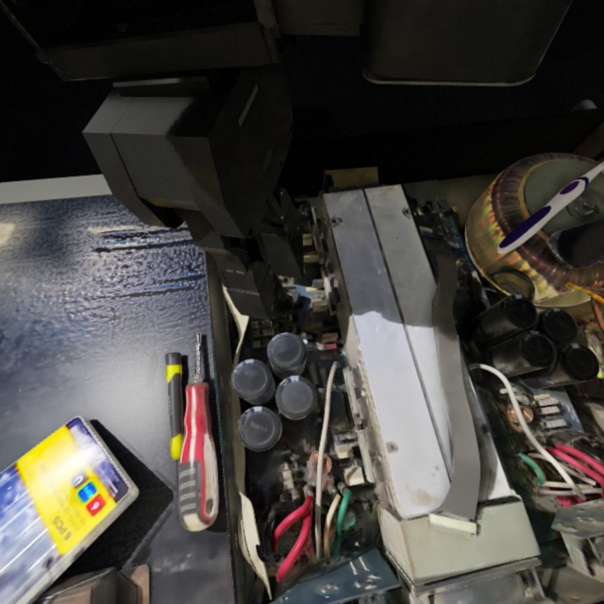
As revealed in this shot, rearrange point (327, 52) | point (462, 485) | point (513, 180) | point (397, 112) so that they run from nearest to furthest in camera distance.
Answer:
point (462, 485) → point (513, 180) → point (397, 112) → point (327, 52)

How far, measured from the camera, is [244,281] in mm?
200

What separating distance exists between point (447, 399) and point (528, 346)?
8.7 cm

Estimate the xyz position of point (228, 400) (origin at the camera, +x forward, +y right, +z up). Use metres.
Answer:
(0.261, -0.059, -0.080)

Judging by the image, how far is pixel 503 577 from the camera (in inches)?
7.86

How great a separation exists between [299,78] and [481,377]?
1.761 meters

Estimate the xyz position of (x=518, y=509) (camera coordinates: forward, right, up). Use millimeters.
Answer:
(208, 140, -134)

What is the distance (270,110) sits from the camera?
14.5 centimetres

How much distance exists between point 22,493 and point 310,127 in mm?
1102

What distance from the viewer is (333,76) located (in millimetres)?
1606

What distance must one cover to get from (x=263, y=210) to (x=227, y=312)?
0.190 m

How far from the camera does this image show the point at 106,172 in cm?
13.0

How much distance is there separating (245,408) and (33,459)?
177 mm

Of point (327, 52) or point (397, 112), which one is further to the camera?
point (327, 52)

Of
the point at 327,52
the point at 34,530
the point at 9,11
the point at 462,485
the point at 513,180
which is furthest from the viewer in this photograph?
the point at 327,52

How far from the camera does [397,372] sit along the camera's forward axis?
0.780 feet

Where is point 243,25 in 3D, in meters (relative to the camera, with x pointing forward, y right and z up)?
(0.093, -0.017, 0.080)

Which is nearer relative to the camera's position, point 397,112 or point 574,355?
point 574,355

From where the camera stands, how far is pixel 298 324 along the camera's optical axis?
0.305 m

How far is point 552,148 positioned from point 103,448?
1.866ft

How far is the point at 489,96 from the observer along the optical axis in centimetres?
158.7

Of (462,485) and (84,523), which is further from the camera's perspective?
(84,523)

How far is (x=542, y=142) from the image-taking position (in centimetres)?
37.2
